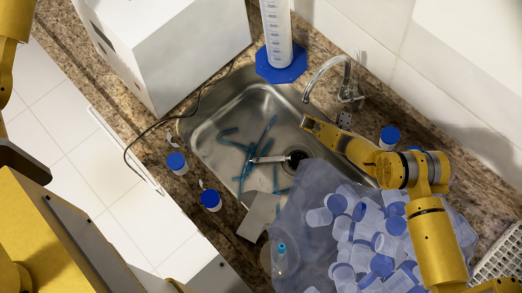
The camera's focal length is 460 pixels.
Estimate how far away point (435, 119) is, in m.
1.080
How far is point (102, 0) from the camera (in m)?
1.045
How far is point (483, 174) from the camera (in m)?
1.038
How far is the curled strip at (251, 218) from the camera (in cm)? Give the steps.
Physical size ≈ 12.5 cm
Edges: (244, 238), (262, 191)
Apparent size = √((262 - 244)² + (238 - 191)²) = 50 px
Depth = focal length × physical size / apparent size = 460 × 12.5 / 50 = 115.0 cm
